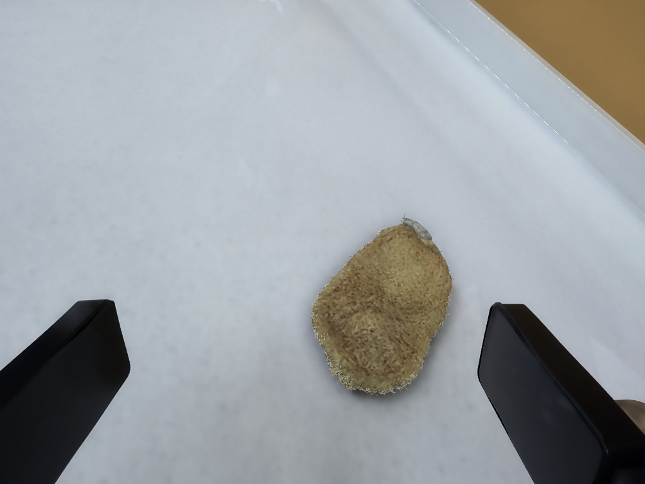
range to the spot at (x=238, y=270): 0.250 m.
depth order the spot at (x=344, y=350) vs the spot at (x=194, y=199) - farther: The spot at (x=194, y=199).
Euclidean the spot at (x=194, y=199)–the spot at (x=581, y=466): 0.259 m.
farther from lens, the spot at (x=210, y=99) or the spot at (x=581, y=466): The spot at (x=210, y=99).
the spot at (x=402, y=339)/the spot at (x=190, y=392) farther from lens: The spot at (x=402, y=339).
the spot at (x=402, y=339) distance from the spot at (x=190, y=392): 0.126 m.
